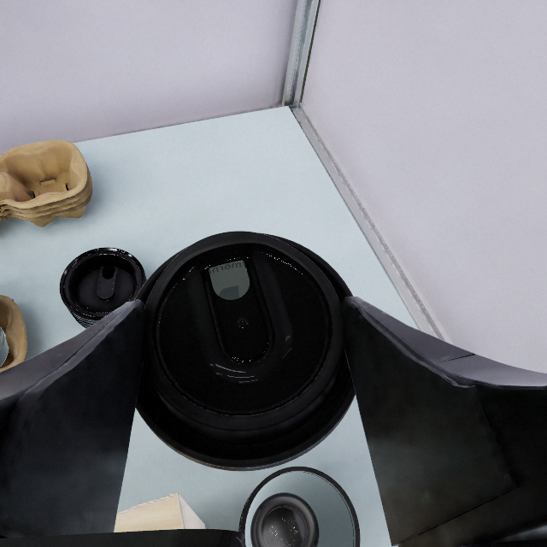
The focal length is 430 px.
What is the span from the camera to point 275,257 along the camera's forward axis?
0.533 feet

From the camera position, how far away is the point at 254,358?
14.8 cm

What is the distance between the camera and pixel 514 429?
63 millimetres

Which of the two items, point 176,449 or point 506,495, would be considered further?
point 176,449

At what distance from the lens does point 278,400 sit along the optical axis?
13.9cm

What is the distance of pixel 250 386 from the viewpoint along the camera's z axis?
14.1 cm

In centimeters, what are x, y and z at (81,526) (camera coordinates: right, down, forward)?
(-4.2, 5.5, 9.3)

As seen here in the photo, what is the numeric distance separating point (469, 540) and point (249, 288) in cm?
10.2

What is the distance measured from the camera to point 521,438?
0.201 feet

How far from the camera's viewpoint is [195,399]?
0.454 ft

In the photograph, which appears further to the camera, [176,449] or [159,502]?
[159,502]

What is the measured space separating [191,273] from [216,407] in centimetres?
4.9

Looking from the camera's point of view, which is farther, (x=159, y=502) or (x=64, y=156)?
(x=64, y=156)

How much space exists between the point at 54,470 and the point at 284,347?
80 millimetres

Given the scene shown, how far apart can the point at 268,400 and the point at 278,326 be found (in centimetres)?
2.5

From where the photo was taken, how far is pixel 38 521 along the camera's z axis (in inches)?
2.93

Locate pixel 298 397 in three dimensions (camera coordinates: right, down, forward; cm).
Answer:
(0.8, 3.9, 13.7)
